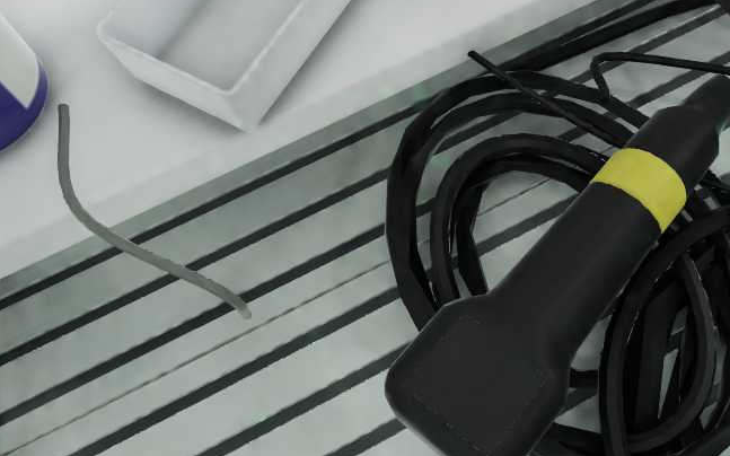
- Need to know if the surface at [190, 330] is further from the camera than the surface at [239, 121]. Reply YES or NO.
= YES
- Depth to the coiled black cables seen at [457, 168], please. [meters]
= 0.294
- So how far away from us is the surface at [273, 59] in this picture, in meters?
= 0.251
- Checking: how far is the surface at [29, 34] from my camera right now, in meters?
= 0.301
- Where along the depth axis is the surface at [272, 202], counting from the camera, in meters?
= 0.336
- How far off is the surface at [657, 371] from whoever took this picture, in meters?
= 0.268
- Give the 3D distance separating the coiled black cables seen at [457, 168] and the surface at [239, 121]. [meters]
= 0.091
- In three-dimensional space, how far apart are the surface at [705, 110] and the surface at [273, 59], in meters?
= 0.166
